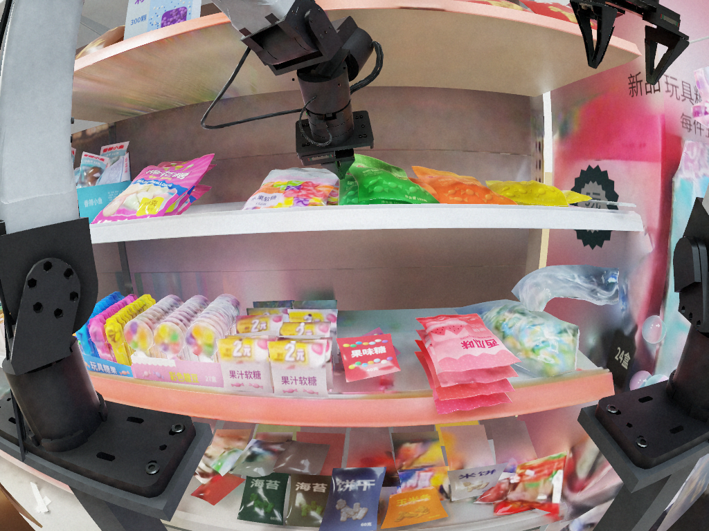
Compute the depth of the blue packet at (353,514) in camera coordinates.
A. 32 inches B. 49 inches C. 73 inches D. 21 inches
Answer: D.
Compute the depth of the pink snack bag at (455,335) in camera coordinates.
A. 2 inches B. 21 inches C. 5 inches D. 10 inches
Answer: B.
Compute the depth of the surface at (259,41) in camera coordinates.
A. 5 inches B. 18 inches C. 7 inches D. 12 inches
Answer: D.
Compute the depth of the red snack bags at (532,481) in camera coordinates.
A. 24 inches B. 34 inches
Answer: A.
